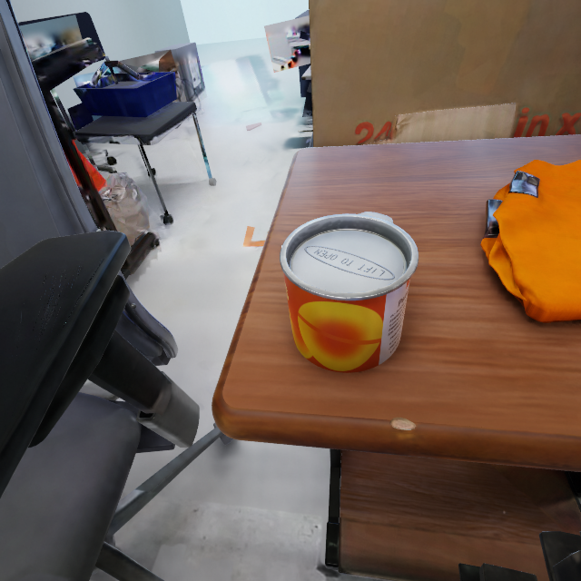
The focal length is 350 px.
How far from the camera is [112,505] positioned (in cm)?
37.4

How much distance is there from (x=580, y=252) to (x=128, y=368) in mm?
351

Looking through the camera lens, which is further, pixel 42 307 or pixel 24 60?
pixel 24 60

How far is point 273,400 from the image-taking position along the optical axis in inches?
7.07

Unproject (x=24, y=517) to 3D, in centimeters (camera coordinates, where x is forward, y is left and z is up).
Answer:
(36.4, 27.4, -23.5)

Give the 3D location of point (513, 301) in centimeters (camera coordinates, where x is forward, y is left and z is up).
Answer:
(21.2, -13.4, -0.7)

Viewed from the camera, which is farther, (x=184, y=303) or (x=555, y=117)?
(x=184, y=303)

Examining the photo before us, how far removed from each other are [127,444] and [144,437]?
3.23 inches

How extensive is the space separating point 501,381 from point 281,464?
82.4 cm

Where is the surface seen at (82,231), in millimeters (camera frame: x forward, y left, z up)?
(379, 224, 63)

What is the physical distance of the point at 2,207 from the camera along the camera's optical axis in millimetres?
365

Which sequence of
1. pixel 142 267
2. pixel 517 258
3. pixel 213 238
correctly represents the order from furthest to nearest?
1. pixel 213 238
2. pixel 142 267
3. pixel 517 258

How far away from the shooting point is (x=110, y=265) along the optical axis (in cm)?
24.8

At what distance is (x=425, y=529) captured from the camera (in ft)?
2.317

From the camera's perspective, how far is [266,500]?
32.65 inches

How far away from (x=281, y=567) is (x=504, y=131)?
2.843 ft

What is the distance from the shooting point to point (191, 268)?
155.0 cm

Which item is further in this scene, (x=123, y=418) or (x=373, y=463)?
(x=373, y=463)

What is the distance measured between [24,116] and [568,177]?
0.474 metres

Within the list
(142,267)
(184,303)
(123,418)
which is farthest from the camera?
(142,267)

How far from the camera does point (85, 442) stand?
1.421 feet

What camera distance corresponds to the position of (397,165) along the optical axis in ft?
1.185

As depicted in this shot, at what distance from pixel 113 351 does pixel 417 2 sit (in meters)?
0.441
